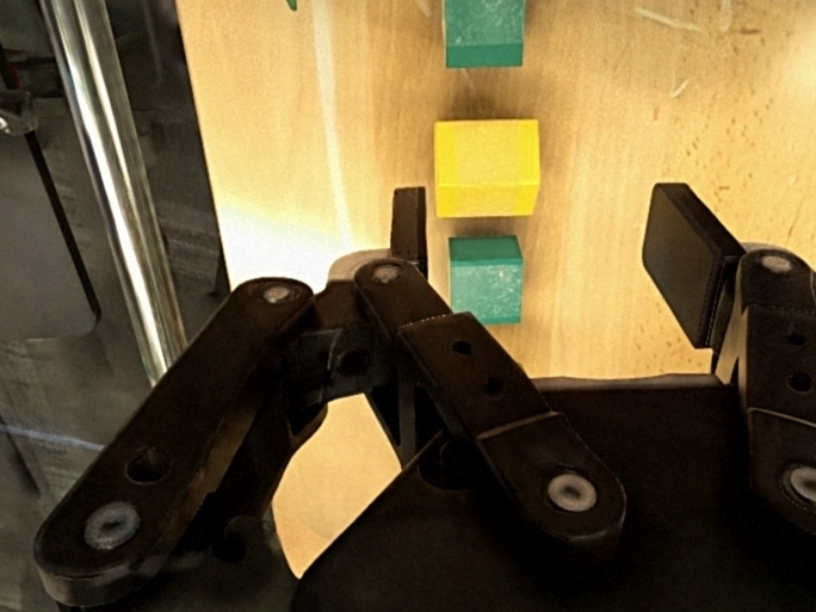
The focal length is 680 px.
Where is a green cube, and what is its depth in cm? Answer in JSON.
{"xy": [478, 20], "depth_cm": 23.0}
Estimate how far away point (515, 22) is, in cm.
23.0
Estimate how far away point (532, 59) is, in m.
0.28
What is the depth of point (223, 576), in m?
0.08
